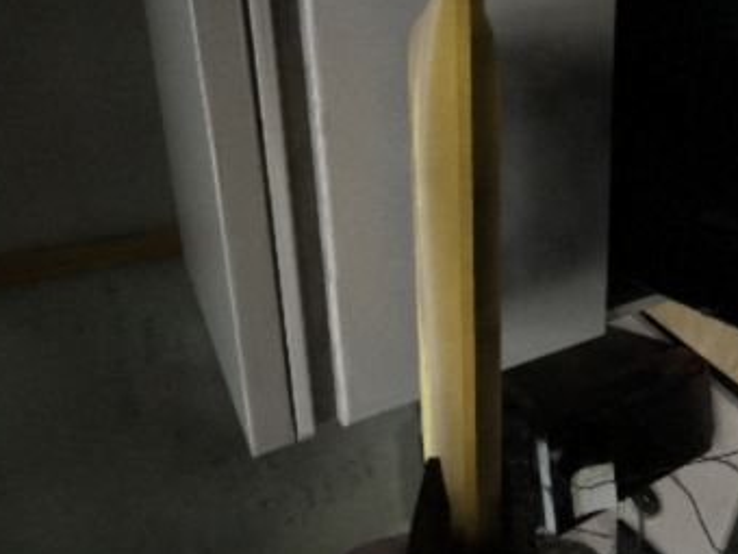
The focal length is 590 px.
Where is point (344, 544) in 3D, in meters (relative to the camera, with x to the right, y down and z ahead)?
(-0.033, 0.760, 1.897)

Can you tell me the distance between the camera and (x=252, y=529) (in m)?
1.71

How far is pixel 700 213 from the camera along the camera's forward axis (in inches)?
28.59

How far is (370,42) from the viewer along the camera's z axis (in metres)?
0.39

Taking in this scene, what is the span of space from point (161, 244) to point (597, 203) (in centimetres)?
93.1

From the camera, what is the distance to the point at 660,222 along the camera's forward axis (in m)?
0.74

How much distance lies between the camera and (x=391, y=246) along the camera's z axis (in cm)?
44.3

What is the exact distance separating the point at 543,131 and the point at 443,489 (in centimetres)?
39.0

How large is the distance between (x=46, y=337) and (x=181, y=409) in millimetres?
317

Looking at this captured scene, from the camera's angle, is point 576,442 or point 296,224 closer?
point 296,224

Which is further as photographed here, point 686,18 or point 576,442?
point 576,442

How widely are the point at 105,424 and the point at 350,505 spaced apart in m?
0.74

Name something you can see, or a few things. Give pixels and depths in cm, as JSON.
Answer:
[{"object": "yellow padded envelope", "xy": [463, 281], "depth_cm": 9.4}]

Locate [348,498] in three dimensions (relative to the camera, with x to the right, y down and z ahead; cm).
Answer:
(-2.1, 60.4, 180.6)

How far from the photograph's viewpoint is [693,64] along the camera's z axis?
0.59 m

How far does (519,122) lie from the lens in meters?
0.45

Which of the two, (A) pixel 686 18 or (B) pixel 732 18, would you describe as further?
(A) pixel 686 18

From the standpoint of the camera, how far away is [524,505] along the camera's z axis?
12.2 cm
